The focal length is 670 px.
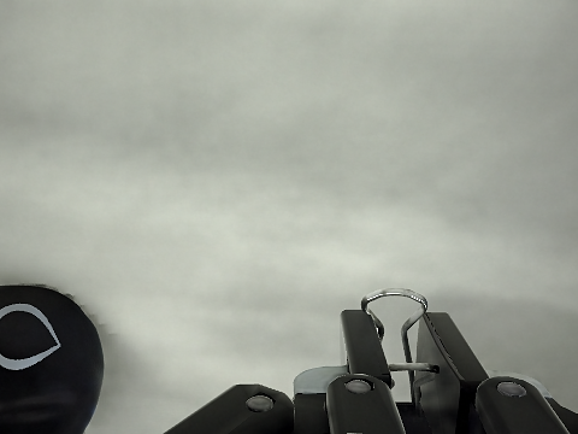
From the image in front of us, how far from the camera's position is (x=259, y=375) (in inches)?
9.46

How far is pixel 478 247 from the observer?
0.196 m

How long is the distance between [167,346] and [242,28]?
12.1cm

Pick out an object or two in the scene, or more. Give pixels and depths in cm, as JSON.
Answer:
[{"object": "black binder clip", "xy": [412, 411], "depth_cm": 18.1}]

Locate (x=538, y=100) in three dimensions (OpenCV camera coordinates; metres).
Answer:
(0.060, -0.028, 0.164)

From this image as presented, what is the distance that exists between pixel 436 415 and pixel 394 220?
0.059m

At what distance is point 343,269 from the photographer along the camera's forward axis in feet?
0.668

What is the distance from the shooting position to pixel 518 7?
0.148 meters

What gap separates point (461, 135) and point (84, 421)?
0.447 feet

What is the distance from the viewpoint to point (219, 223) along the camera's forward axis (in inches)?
7.58

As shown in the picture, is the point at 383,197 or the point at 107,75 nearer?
the point at 107,75

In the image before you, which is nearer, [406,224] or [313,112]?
[313,112]

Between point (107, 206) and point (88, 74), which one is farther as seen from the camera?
point (107, 206)

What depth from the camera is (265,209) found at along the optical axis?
18.9 cm

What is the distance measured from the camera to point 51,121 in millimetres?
171

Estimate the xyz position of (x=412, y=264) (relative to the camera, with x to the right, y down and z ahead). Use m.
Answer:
(0.037, 0.014, 0.201)

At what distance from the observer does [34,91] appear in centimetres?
16.5

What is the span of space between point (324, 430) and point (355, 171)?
0.257ft
